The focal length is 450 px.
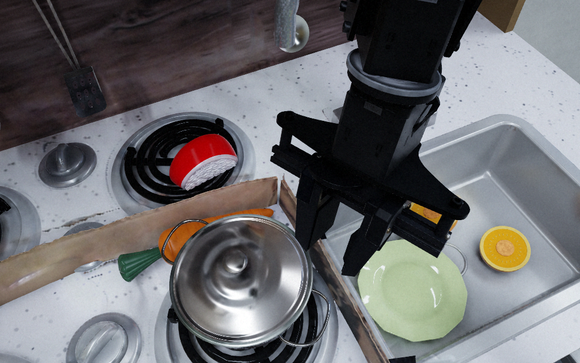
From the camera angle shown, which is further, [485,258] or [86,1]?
[485,258]

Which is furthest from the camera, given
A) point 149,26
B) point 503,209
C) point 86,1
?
point 503,209

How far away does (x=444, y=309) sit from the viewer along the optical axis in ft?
1.27

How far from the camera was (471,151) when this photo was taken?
1.453ft

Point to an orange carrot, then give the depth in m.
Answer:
[129,261], 0.329 m

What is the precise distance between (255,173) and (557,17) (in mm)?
725

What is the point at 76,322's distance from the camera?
0.33 meters

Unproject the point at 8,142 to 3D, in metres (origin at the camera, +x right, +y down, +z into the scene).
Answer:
(-0.266, -0.037, 0.429)

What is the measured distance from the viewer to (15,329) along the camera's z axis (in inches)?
12.96

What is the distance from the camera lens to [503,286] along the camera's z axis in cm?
40.6

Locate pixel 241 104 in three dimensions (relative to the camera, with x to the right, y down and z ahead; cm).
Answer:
(-4.9, -7.9, 46.2)

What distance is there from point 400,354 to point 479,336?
0.263 ft

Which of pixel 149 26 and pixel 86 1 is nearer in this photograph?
pixel 86 1

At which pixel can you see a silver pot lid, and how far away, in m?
(224, 302), 0.278 m

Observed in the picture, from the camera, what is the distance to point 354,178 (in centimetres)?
21.5

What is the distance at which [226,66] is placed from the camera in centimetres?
47.0

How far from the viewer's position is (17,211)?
38.2 centimetres

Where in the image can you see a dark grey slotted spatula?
(71,76)

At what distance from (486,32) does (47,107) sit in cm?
47.3

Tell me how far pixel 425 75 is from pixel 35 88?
0.36 meters
